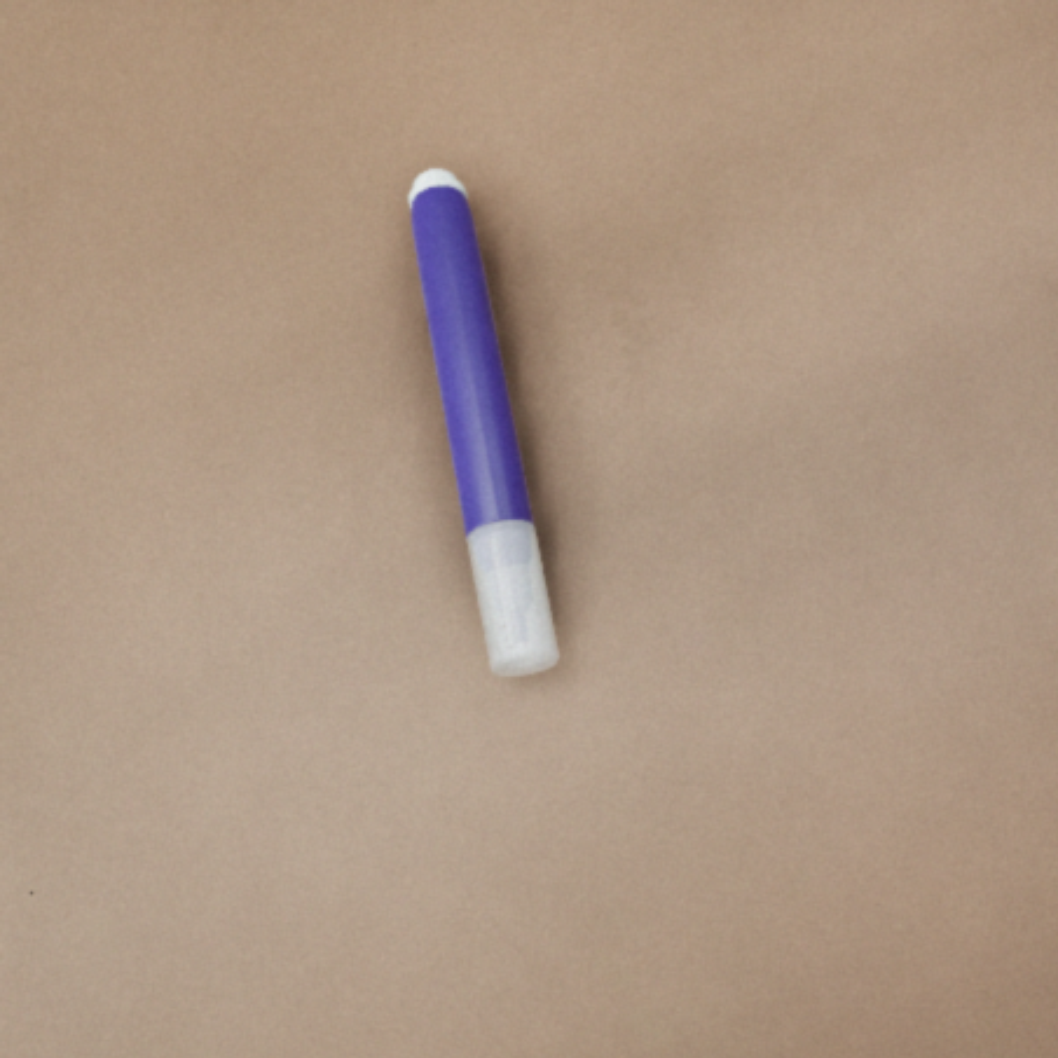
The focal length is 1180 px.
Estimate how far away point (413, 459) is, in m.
0.302
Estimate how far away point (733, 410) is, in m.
0.284
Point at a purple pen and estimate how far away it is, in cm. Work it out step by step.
Location: (502, 466)
Endpoints: (433, 356), (498, 344)
Apparent span = √((498 − 433)² + (356 − 344)²) = 66 px
True span ≈ 1.6 cm
Distance = focal length × true span ÷ apparent span = 1180 × 1.6 ÷ 66 = 28.6 cm
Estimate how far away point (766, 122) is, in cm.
30.2
